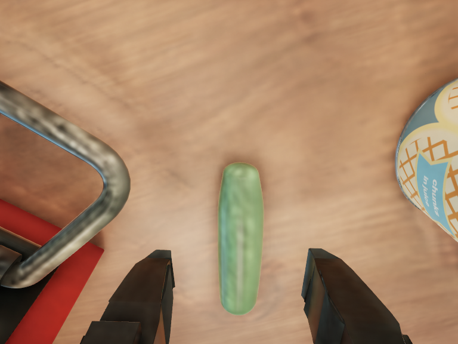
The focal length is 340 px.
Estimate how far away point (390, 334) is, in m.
0.090
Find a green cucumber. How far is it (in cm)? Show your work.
Location: (235, 197)
Edge pixels: (217, 238), (262, 238)
Size in pixels = 262 - 217 = 45 px
Actual size: about 1.9 cm
Depth = focal length * actual size / size in pixels = 340 * 1.9 / 45 = 14.4 cm
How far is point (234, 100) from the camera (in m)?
0.137
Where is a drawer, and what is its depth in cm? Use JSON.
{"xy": [30, 260], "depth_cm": 11.4}
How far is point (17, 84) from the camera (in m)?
0.134
